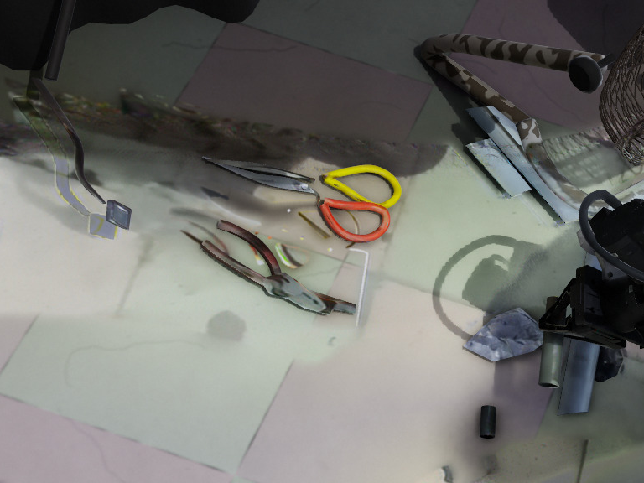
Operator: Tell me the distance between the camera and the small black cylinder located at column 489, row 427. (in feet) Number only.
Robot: 3.8
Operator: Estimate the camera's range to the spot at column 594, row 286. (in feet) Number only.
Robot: 3.3
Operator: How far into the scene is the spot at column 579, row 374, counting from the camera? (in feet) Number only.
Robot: 3.9
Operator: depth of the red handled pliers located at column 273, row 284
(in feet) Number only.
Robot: 4.0
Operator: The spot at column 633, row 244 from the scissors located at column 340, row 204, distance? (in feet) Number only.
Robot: 1.5
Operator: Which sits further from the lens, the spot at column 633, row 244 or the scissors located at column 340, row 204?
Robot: scissors located at column 340, row 204
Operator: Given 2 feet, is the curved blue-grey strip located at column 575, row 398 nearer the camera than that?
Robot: no
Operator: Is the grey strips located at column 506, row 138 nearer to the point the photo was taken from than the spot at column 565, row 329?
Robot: no
